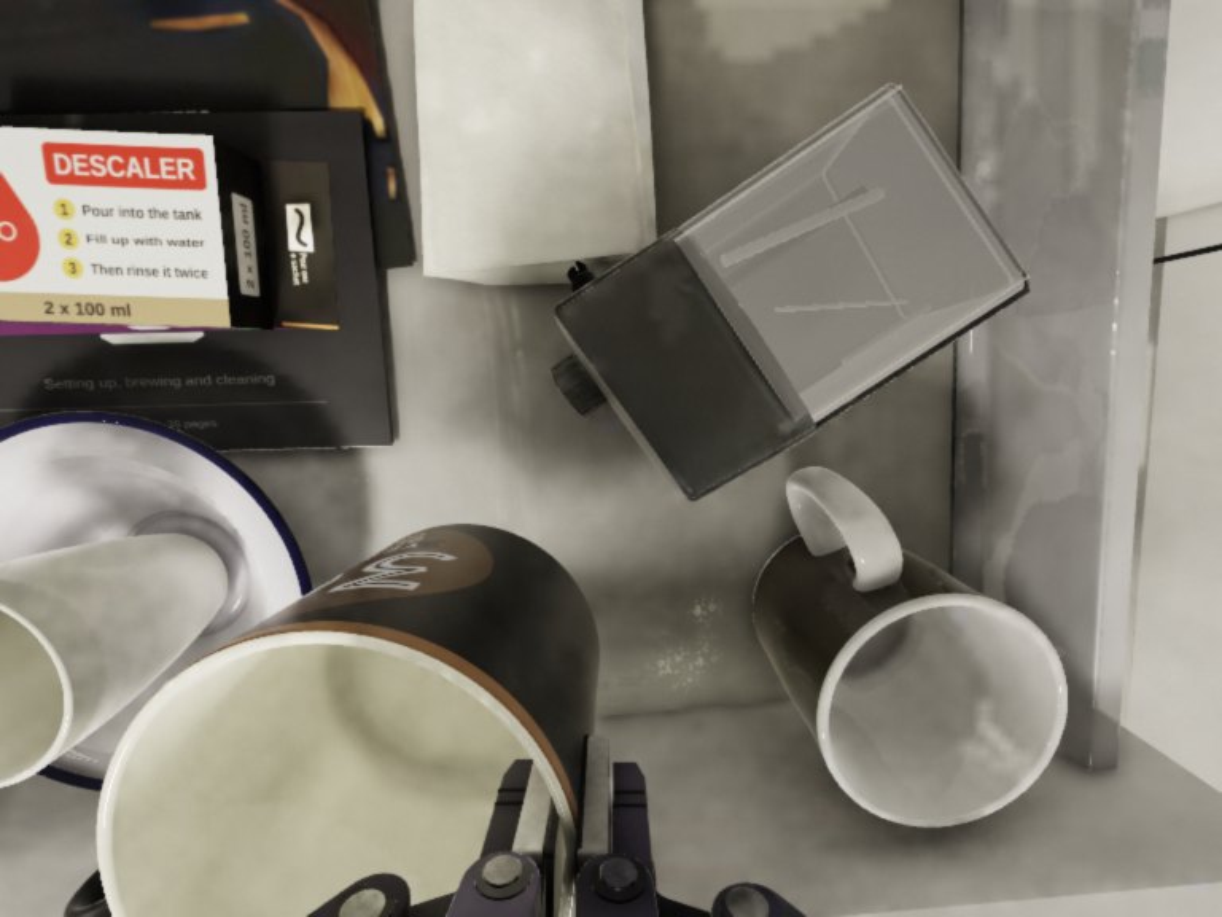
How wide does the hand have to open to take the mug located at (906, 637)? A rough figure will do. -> 8 cm
